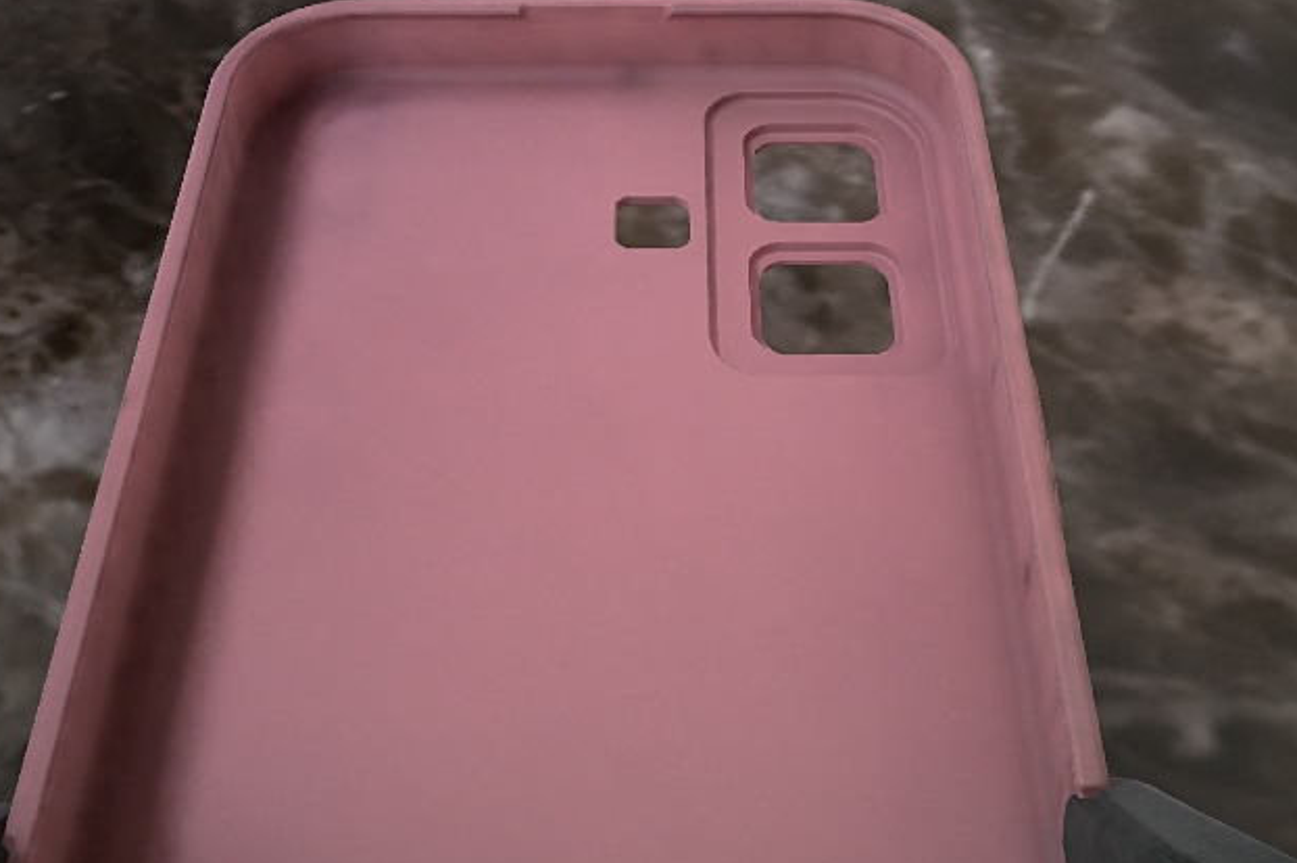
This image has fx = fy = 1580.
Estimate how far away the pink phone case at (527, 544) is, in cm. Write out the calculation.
Actual size ≈ 7.4 cm
Opposite edges: (83, 544), (1065, 544)
Apparent size = 1065 − 83 = 982 px
Depth = focal length × actual size / apparent size = 1580 × 7.4 / 982 = 11.9 cm
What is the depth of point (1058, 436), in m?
0.192
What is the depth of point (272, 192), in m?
0.155
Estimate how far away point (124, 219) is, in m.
0.211
